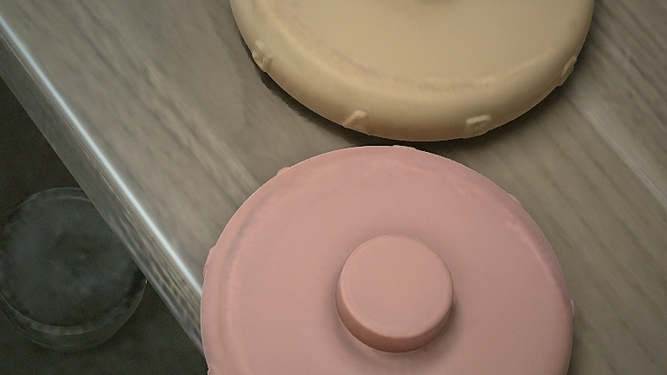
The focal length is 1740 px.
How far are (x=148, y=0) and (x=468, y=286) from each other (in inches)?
4.46

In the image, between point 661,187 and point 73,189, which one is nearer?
point 661,187

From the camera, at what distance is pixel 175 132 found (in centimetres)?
41.7

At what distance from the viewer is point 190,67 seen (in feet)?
1.397

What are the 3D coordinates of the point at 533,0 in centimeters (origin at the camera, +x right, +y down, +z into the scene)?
(4.9, -4.6, 42.5)

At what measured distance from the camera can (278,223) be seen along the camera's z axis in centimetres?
38.9

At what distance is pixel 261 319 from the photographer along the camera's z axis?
0.377 metres

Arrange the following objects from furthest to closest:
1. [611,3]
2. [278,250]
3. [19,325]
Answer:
[19,325], [611,3], [278,250]

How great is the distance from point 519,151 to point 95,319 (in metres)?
0.860

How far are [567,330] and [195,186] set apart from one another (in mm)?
94

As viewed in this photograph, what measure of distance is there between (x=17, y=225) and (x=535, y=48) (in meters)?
0.910

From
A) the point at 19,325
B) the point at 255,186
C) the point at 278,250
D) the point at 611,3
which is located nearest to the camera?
the point at 278,250

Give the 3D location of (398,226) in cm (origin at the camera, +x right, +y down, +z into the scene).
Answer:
(1.5, 0.9, 39.1)

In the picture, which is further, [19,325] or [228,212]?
[19,325]

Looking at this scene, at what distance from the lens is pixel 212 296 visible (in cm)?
38.1

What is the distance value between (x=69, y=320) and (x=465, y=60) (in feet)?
2.867

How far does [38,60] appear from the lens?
42.2 cm

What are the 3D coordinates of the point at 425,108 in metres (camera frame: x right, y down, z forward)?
(0.022, -0.019, 0.409)

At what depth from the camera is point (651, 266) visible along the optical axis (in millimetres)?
414

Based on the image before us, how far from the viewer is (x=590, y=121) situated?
43.1cm

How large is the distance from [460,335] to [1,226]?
93.5cm

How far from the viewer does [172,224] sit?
40.5cm
